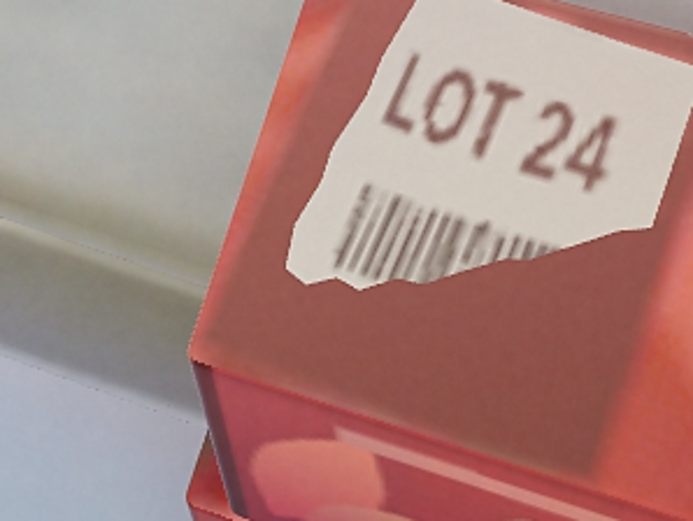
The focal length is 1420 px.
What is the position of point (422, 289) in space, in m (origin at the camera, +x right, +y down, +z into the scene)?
(0.013, 0.005, 0.242)

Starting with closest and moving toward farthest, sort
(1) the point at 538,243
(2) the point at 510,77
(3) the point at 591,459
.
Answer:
1. (3) the point at 591,459
2. (1) the point at 538,243
3. (2) the point at 510,77

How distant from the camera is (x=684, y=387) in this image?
0.753ft

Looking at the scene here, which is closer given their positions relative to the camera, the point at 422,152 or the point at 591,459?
the point at 591,459

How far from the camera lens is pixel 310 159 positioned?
25.9cm

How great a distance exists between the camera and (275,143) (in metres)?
0.262

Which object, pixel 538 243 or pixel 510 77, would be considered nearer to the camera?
pixel 538 243

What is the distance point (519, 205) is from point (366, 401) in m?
0.047

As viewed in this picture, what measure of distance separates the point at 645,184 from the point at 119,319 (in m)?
0.243

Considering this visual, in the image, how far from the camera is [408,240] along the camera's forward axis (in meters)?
0.248

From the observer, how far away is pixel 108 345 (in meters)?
0.453

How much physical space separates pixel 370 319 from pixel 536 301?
0.028m

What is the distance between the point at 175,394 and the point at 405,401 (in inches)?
8.73

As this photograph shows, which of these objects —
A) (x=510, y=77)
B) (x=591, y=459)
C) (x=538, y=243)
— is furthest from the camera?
(x=510, y=77)

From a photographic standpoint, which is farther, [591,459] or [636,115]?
[636,115]

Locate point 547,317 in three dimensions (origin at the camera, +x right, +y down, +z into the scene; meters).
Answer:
(0.034, 0.010, 0.238)

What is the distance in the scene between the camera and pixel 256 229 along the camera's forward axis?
25.1 centimetres

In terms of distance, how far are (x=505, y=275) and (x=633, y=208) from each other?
0.088ft

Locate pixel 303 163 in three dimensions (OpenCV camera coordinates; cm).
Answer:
(-0.8, -1.7, 25.9)

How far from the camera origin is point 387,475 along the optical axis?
0.245 m

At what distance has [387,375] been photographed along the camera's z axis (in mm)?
233

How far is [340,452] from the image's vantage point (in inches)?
9.61
